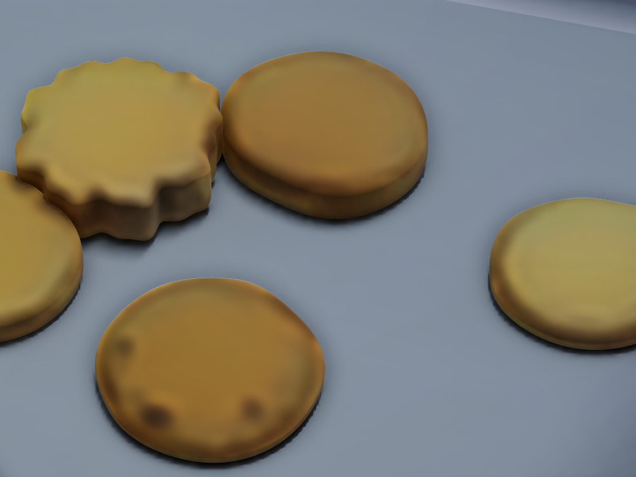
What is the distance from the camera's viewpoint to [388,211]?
54.0cm

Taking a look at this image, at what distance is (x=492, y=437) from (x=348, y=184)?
6.6cm

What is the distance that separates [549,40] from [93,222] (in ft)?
0.379

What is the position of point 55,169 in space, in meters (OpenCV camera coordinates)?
(-0.054, -0.014, 0.530)

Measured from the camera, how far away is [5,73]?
1.865ft

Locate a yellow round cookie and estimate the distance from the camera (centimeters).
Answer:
[7,241], 52.2 centimeters

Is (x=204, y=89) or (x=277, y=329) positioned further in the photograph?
(x=204, y=89)

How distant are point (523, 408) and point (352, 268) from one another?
0.162ft

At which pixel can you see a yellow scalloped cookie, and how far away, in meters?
(86, 126), 0.538 meters

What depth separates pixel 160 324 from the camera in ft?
1.664

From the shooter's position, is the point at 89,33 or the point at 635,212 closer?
the point at 635,212

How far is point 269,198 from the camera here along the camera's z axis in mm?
541

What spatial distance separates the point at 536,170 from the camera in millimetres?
548

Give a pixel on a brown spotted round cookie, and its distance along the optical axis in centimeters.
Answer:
(228,358), 50.1 centimeters

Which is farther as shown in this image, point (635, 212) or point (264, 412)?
point (635, 212)

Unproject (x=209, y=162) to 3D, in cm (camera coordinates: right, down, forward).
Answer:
(-2.3, -1.6, 53.8)

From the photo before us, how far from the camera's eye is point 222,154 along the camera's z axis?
0.551m

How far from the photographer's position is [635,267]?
1.704 ft

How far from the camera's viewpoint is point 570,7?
0.582 meters

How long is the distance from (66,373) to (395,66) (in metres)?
0.111
